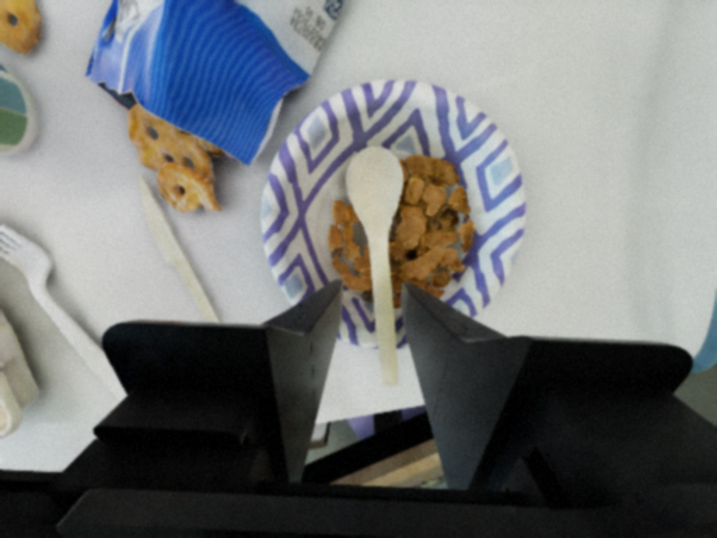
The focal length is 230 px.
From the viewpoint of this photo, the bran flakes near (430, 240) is 152 mm away.
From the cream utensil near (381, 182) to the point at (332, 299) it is 96 mm.
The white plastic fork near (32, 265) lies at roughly 176 mm from the camera.
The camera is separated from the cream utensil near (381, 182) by 148 mm.
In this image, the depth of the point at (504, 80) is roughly 147 mm.
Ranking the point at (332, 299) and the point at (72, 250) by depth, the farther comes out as the point at (72, 250).
